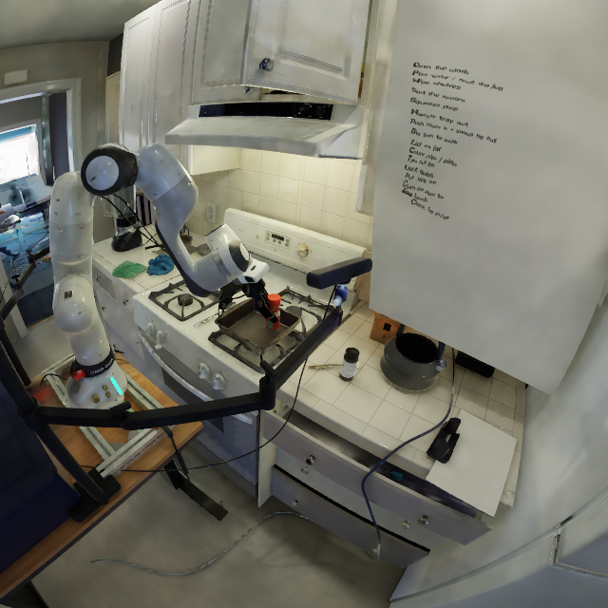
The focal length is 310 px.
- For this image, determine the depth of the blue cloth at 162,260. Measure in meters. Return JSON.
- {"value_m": 1.400}
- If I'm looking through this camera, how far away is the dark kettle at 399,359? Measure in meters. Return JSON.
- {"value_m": 0.887}
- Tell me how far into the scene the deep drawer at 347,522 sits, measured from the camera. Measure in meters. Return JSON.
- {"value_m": 1.028}
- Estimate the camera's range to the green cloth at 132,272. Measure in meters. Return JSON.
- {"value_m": 1.348}
